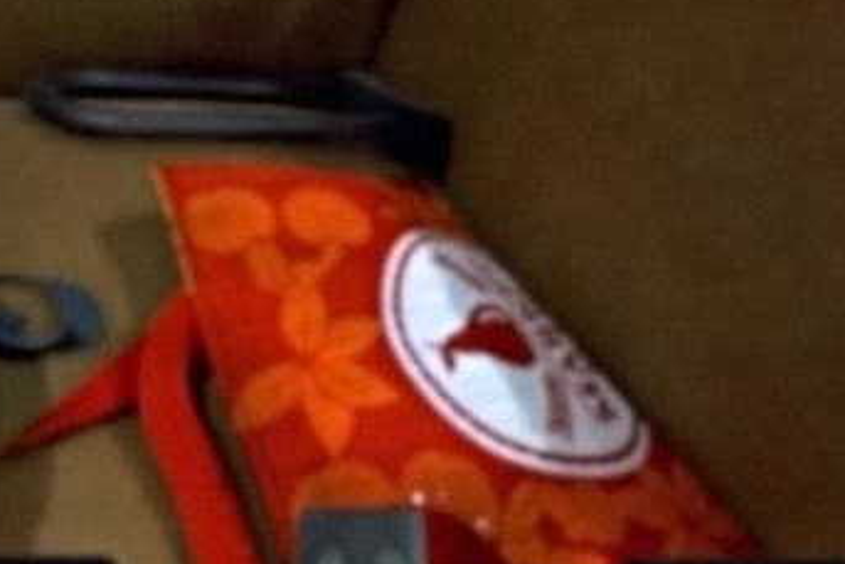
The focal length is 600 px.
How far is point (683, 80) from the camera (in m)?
0.289
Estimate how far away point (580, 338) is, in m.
0.367
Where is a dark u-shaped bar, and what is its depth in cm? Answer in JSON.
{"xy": [380, 107], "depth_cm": 46.1}
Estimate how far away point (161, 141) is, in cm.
38.5
